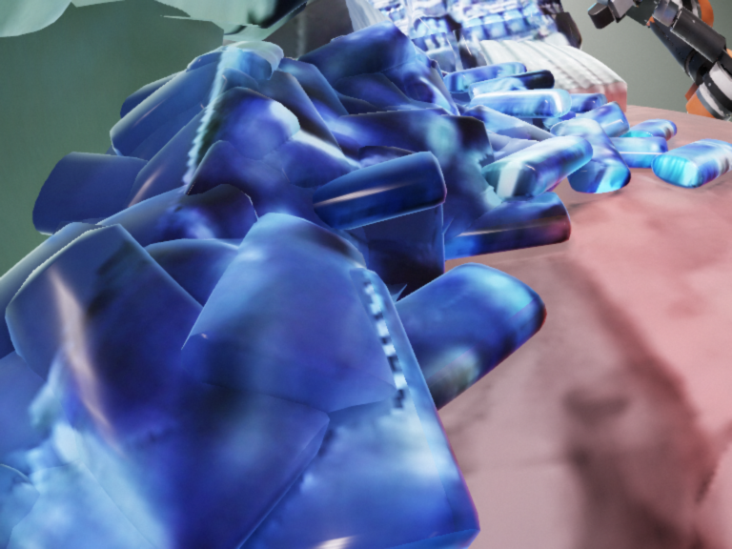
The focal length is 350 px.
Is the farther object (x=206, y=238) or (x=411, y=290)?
(x=411, y=290)

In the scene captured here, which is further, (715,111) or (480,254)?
(715,111)

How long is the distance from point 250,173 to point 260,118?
0.02 m

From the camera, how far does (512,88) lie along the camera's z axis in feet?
0.66

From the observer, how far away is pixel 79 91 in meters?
0.09

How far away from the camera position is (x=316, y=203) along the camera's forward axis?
0.11 metres

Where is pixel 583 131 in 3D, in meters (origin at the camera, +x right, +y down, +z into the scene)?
(0.129, -0.085, 0.168)

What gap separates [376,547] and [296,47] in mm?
387

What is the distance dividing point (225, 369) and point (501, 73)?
0.27 m

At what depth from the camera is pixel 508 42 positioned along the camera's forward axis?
17.38 inches

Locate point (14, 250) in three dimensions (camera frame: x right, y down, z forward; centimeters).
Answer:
(-10.9, -0.8, 7.0)

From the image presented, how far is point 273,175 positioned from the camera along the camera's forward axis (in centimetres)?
10.3

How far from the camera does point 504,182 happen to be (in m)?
0.13

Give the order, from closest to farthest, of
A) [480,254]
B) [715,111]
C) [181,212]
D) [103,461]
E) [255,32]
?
[103,461]
[181,212]
[480,254]
[255,32]
[715,111]

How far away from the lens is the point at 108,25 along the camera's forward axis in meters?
0.09

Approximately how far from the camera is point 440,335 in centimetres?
7.9

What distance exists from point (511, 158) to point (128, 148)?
5.82 inches
